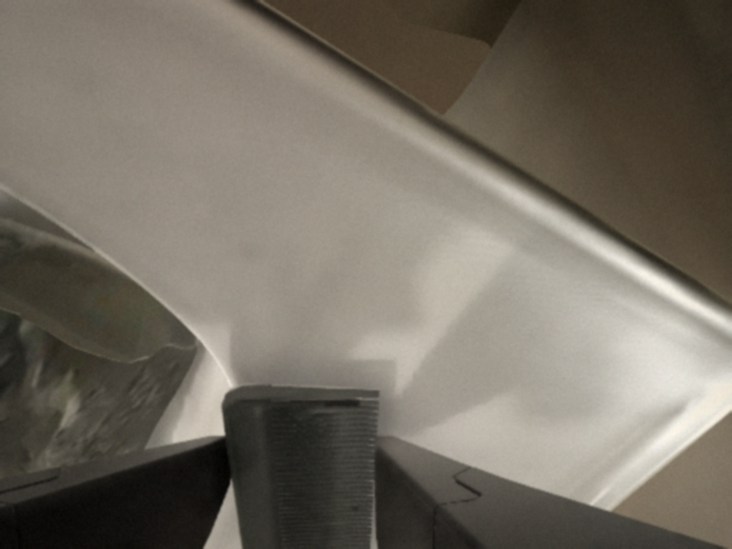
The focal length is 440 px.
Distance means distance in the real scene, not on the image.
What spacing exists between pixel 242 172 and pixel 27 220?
179 millimetres

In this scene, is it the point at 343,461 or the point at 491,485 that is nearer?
the point at 491,485

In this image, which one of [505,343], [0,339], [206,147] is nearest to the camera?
[206,147]

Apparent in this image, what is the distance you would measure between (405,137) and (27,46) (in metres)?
0.057

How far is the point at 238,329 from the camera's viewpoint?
0.285ft

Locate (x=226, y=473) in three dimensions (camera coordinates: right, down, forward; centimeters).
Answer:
(-2.9, 4.2, 9.2)

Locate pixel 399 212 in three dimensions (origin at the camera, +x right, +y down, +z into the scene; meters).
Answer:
(0.006, -0.011, 0.077)

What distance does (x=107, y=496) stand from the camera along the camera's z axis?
0.180 ft

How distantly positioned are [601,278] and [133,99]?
0.088 m

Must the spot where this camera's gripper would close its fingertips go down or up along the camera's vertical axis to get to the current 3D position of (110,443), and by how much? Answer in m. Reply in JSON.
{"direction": "down", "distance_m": 0.045}

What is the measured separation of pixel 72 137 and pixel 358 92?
0.046 metres

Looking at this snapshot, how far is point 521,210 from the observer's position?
0.257 ft

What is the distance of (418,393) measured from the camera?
0.317ft

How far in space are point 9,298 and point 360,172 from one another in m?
0.152

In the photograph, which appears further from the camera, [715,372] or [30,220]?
[30,220]

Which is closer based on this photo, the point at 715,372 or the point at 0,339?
the point at 715,372

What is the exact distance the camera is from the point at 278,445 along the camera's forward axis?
0.299 ft

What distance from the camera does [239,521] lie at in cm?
10.0

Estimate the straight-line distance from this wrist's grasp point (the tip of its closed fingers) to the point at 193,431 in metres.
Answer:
0.141

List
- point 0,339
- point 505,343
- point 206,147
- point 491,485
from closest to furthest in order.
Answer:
point 491,485
point 206,147
point 505,343
point 0,339

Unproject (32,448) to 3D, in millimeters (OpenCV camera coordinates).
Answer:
(-154, 80, 202)

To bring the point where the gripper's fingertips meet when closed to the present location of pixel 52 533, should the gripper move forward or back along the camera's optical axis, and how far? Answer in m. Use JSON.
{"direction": "back", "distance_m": 0.048}

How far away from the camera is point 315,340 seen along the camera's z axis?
89mm

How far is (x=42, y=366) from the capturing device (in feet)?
0.625

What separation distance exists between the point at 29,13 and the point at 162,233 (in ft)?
0.116

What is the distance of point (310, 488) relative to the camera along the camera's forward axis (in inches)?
3.82

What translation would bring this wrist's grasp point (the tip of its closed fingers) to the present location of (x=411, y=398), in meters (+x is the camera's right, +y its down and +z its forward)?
(0.022, -0.011, 0.002)
